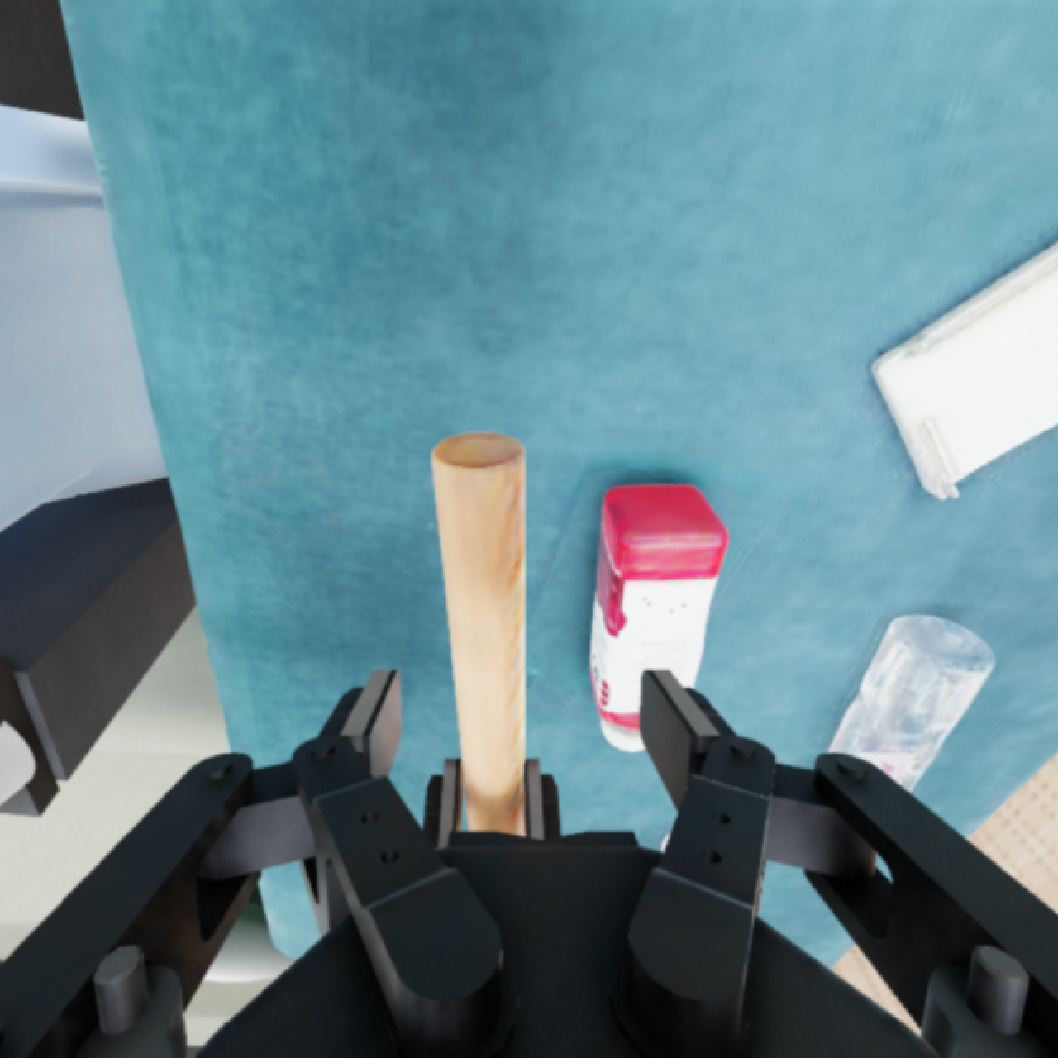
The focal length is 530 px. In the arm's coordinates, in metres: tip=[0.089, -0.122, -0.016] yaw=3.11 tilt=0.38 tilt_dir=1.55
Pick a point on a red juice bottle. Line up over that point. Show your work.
Red juice bottle: at (630, 627)
Where the gripper would land: (517, 643)
Error right in the picture ≈ 0.071 m
Error up in the picture ≈ -0.081 m, after correcting for the viewing angle (in raw pixels, the point is above the landing spot)
Picture right, in the arm's axes = (cos(yaw), sin(yaw)) = (cos(3.11), sin(3.11)) = (-1.000, 0.032)
Picture up, in the arm's axes = (-sin(yaw), cos(yaw)) = (-0.032, -1.000)
Move = error right × picture right + error up × picture up = 0.071 × (-1.000, 0.032) + (-0.081) × (-0.032, -1.000) = (-0.068, 0.083) m
New position = tip + move = (0.089, -0.122) + (-0.068, 0.083) = (0.021, -0.039) m
Length of the move = √((-0.068)² + 0.083²) = 0.107 m
Lined up already (within 0.02 m)? 0.107 ≥ 0.02, so no
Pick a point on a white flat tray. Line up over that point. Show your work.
White flat tray: at (1017, 349)
Where the gripper would land: (517, 643)
Error right in the picture ≈ 0.261 m
Error up in the picture ≈ 0.059 m
Picture right, in the arm's axes = (cos(yaw), sin(yaw)) = (cos(3.11), sin(3.11)) = (-1.000, 0.032)
Picture up, in the arm's axes = (-sin(yaw), cos(yaw)) = (-0.032, -1.000)
Move = error right × picture right + error up × picture up = 0.261 × (-1.000, 0.032) + 0.059 × (-0.032, -1.000) = (-0.263, -0.051) m
New position = tip + move = (0.089, -0.122) + (-0.263, -0.051) = (-0.174, -0.173) m
Length of the move = √((-0.263)² + (-0.051)²) = 0.268 m
Lined up already (within 0.02 m)? 0.268 ≥ 0.02, so no
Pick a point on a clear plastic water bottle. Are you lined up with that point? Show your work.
Clear plastic water bottle: at (900, 724)
Where the gripper would land: (517, 643)
Error right in the picture ≈ 0.271 m
Error up in the picture ≈ -0.180 m
Picture right, in the arm's axes = (cos(yaw), sin(yaw)) = (cos(3.11), sin(3.11)) = (-1.000, 0.032)
Picture up, in the arm's axes = (-sin(yaw), cos(yaw)) = (-0.032, -1.000)
Move = error right × picture right + error up × picture up = 0.271 × (-1.000, 0.032) + (-0.180) × (-0.032, -1.000) = (-0.265, 0.189) m
New position = tip + move = (0.089, -0.122) + (-0.265, 0.189) = (-0.176, 0.067) m
Length of the move = √((-0.265)² + 0.189²) = 0.325 m
Lined up (within 0.02 m)? 0.325 ≥ 0.02, so no
